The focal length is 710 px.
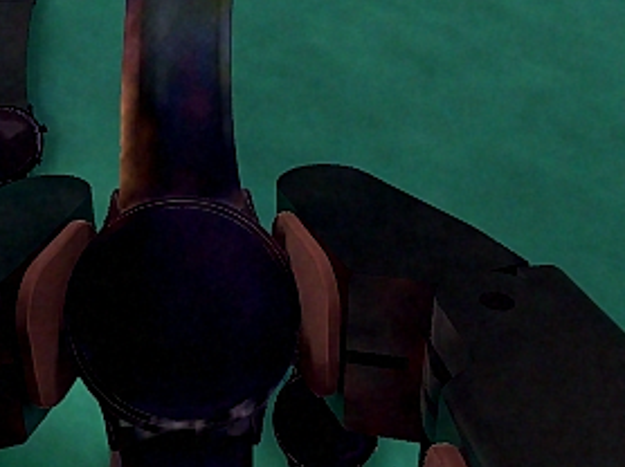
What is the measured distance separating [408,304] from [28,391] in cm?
6.7

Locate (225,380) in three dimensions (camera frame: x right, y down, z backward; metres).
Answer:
(-0.016, 0.026, -0.129)

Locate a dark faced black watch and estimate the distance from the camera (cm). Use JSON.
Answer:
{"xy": [207, 308], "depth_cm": 13.1}

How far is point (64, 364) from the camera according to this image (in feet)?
0.431

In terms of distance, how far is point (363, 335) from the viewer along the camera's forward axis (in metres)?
0.123

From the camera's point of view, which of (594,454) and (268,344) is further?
(268,344)

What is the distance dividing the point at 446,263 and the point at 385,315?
0.013m

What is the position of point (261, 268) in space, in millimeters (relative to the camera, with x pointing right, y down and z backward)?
(-10, 6, -134)

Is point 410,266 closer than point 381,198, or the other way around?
point 410,266

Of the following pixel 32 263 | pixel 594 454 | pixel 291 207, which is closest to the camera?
pixel 594 454

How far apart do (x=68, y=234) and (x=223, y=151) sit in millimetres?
33

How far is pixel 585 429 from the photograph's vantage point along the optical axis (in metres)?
0.086

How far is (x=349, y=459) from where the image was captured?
29.8 centimetres

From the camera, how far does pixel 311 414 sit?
30.3 cm

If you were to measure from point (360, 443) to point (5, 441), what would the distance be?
198 mm

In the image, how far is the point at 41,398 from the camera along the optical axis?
12.4 cm

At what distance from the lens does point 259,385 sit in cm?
13.0

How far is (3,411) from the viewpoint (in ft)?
0.396
